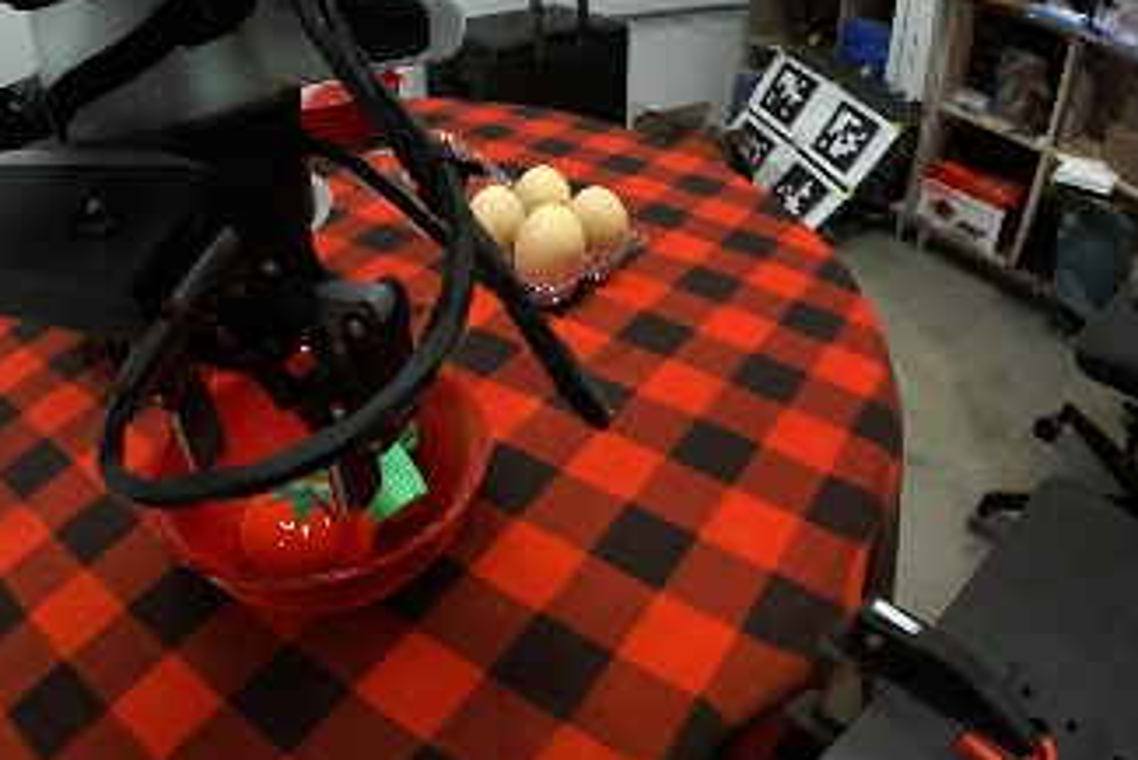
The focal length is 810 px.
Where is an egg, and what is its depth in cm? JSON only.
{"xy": [554, 246], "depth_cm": 50.0}
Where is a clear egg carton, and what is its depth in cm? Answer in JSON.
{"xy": [533, 288], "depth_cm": 52.2}
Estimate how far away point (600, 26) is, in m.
1.70
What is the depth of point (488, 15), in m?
1.76
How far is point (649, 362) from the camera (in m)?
0.49
